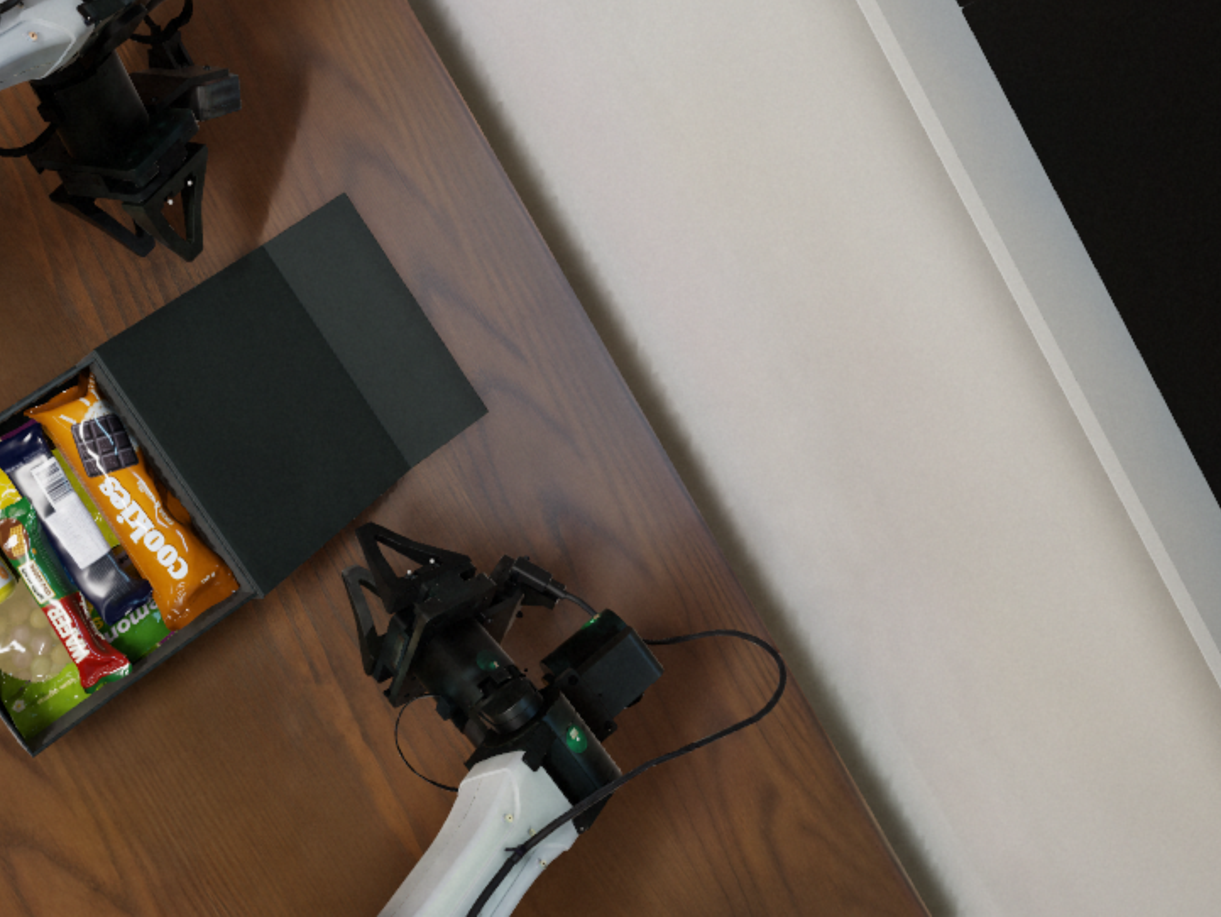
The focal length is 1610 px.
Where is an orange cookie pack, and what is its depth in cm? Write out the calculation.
Pixel: (109, 444)
Endpoints: (60, 394), (206, 609)
Apparent span = √((206 - 60)² + (609 - 394)²) = 260 px
Actual span ≈ 17.5 cm
Depth = focal length × actual span / apparent span = 1610 × 17.5 / 260 = 108.4 cm
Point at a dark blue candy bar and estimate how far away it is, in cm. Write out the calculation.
Pixel: (36, 483)
Endpoints: (12, 436), (132, 612)
Apparent span = √((132 - 12)² + (612 - 436)²) = 213 px
Actual span ≈ 14.2 cm
Depth = focal length × actual span / apparent span = 1610 × 14.2 / 213 = 107.3 cm
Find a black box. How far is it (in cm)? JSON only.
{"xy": [330, 384], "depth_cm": 119.6}
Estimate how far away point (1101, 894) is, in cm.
123.9
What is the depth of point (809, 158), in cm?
105.4
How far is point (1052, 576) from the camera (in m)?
1.076
